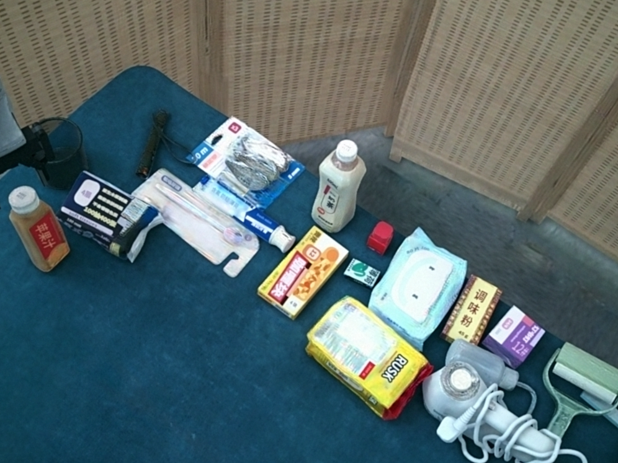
**Question:** Now find how far the yellow snack bag at (388, 357) is from the small purple box at (509, 333).
**Answer:** 0.21 metres

**Question:** Please estimate how far the spot at pixel (15, 446) lies from the green lint roller at (567, 367).
**Answer:** 0.84 metres

**Question:** Camera-to-green lint roller at (567, 367) range?
**Answer:** 1.22 metres

**Question:** Compared with the dark blue tissue pack at (98, 211), is the spot at pixel (508, 190) closer to the camera? True or false?
**Answer:** False

**Question:** So which is further, the yellow snack bag at (388, 357) or the spot at pixel (280, 44)?
**Answer:** The spot at pixel (280, 44)

**Question:** camera to the small purple box at (509, 333) distance pls
**Answer:** 1.25 metres

**Question:** How far back from the lens is the spot at pixel (90, 260)?
**Answer:** 1.30 metres

